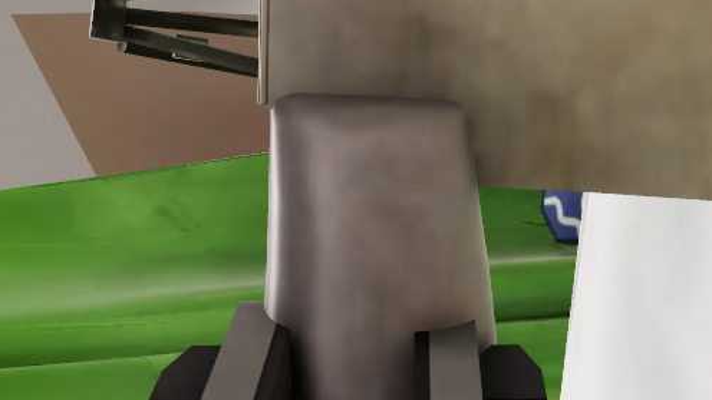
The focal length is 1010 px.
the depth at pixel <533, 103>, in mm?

109

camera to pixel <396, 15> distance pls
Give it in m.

0.106

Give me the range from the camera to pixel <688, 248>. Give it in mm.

291

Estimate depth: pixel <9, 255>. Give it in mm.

1731

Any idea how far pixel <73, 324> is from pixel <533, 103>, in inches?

53.7

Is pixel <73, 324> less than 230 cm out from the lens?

Yes.

